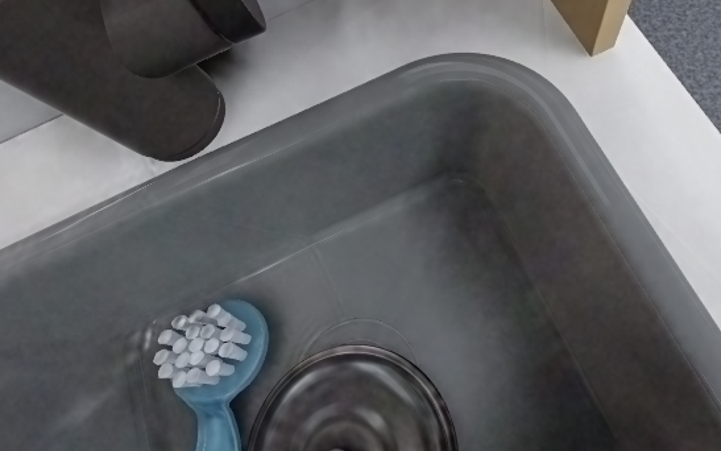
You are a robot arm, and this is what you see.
### In this photo, does the spot at pixel <529, 81> lie less than 200mm from the point the shot was taken from? (yes/no)
Yes

### The spot at pixel <463, 315> closer than 300mm to the lens? (yes/no)
Yes

### In this picture, how far from the camera is the blue brush @ <194, 361>?
Around 182mm

### What's the spatial distance between the blue brush @ <194, 361> and the spot at pixel <389, 147>?
Around 114mm

### Between the spot at pixel <389, 147> and the spot at pixel <284, 252>, which is at greater depth?
The spot at pixel <284, 252>

